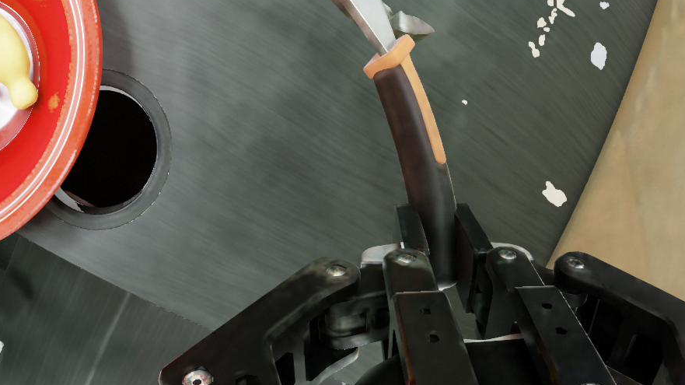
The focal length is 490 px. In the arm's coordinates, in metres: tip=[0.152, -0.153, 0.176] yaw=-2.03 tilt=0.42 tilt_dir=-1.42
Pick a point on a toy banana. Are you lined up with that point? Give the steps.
Toy banana: pixel (7, 50)
Going straight down, the gripper lands at: (320, 186)
Error right in the image ≈ -0.173 m
Error up in the image ≈ 0.083 m
Image right, in the arm's axes = (cos(yaw), sin(yaw)) = (cos(-2.03), sin(-2.03)) = (-0.443, -0.896)
Image up, in the arm's axes = (-sin(yaw), cos(yaw)) = (0.896, -0.443)
Move = error right × image right + error up × image up = -0.173 × (-0.443, -0.896) + 0.083 × (0.896, -0.443) = (0.151, 0.118) m
New position = tip + move = (0.152, -0.153) + (0.151, 0.118) = (0.303, -0.035) m
Distance to move = √(0.151² + 0.118²) = 0.192 m
Lined up (within 0.02 m)? 0.192 ≥ 0.02, so no
